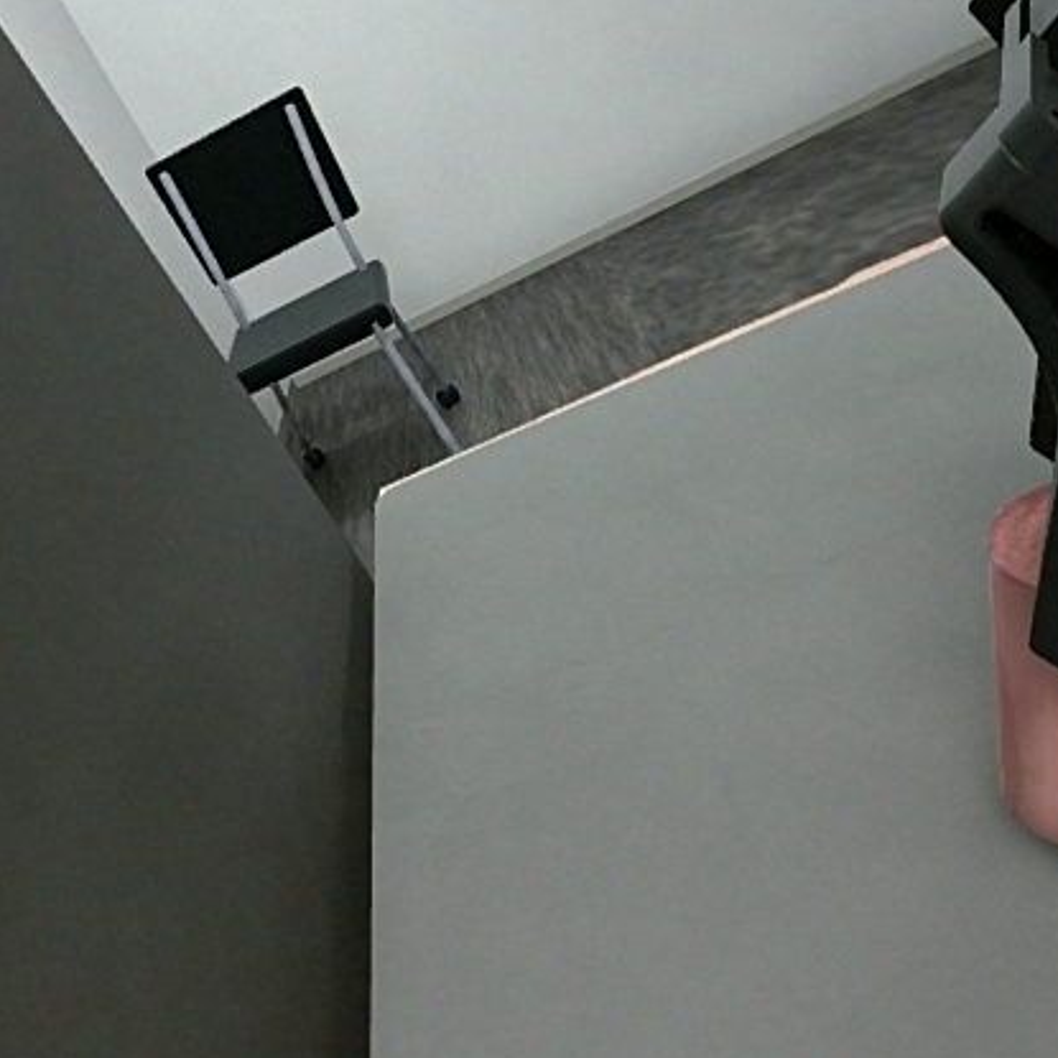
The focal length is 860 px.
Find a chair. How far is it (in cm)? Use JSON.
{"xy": [368, 312], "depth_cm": 201.0}
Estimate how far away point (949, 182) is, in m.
0.125
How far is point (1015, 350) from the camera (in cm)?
43.4
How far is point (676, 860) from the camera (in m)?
0.306
